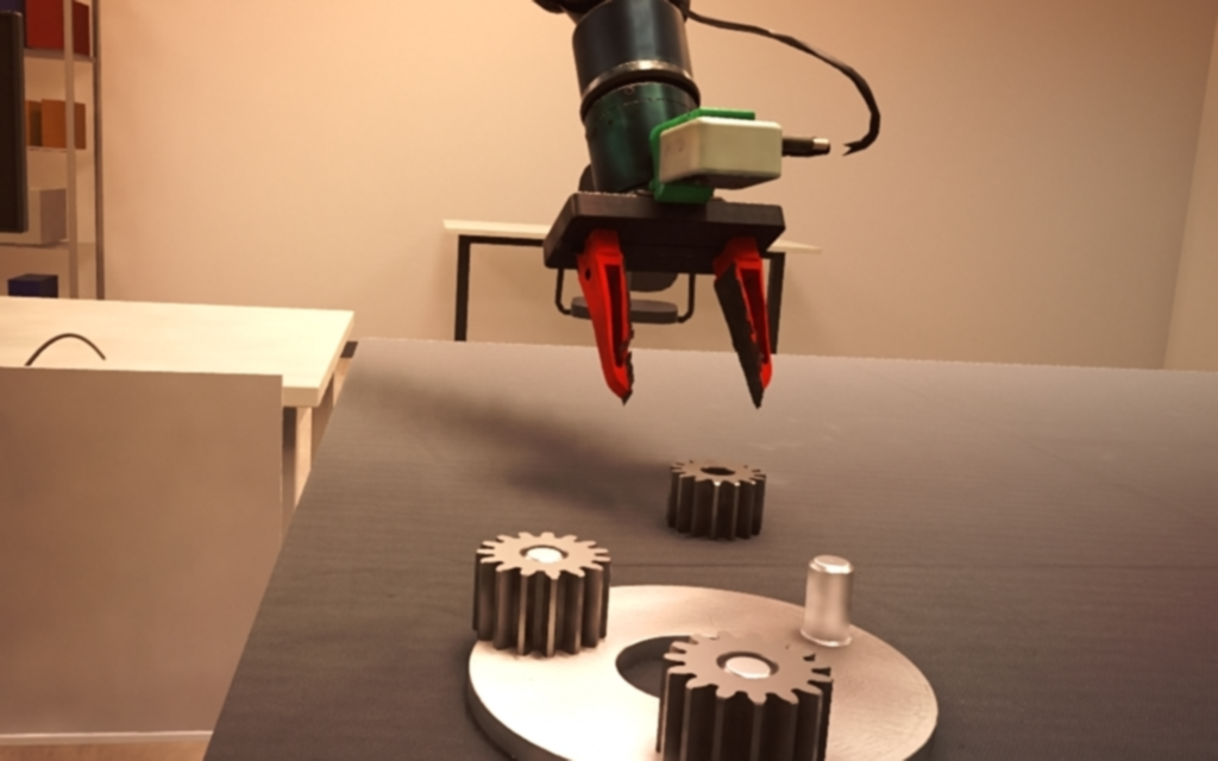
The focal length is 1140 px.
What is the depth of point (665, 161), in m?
0.500
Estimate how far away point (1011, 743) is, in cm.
32.3
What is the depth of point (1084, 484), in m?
0.628
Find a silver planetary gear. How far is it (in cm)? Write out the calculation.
Location: (697, 505)
Edge pixels: (668, 496), (763, 504)
Apparent size = sqrt((763 - 668)^2 + (504 - 496)^2) = 95 px
Physical size: about 4.1 cm
Depth = focal length * physical size / apparent size = 1140 * 4.1 / 95 = 49.2 cm
